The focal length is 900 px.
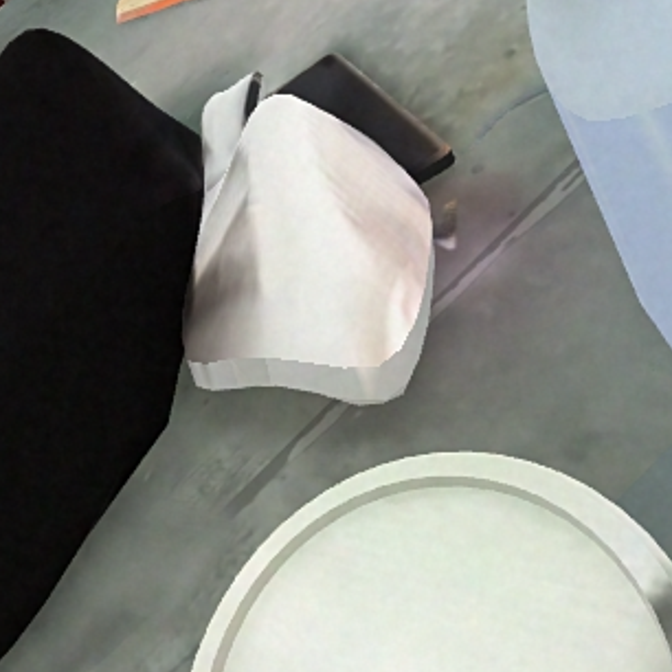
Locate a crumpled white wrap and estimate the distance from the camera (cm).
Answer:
[297, 200], 39.3 cm

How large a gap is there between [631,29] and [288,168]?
17.2cm

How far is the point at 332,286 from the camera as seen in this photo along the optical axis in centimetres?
36.6

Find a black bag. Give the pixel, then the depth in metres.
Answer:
(12, 280), 0.403 metres

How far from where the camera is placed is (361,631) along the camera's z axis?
0.632 feet

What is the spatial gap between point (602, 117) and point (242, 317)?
174 mm

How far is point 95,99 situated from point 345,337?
224 millimetres

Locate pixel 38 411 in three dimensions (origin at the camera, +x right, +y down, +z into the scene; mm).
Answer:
(-129, 33, 377)

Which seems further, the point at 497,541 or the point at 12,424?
the point at 12,424

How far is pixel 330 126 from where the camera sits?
41.0 cm

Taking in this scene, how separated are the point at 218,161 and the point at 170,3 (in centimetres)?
31.9

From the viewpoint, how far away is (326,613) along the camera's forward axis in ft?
0.653

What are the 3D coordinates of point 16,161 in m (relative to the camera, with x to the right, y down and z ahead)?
(-0.167, -0.091, 0.446)

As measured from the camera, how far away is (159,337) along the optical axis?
414 millimetres

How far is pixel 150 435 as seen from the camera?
416 millimetres

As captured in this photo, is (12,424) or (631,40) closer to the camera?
(631,40)

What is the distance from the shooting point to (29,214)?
0.424 m

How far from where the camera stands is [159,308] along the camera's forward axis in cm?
41.5

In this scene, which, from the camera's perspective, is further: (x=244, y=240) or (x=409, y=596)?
(x=244, y=240)
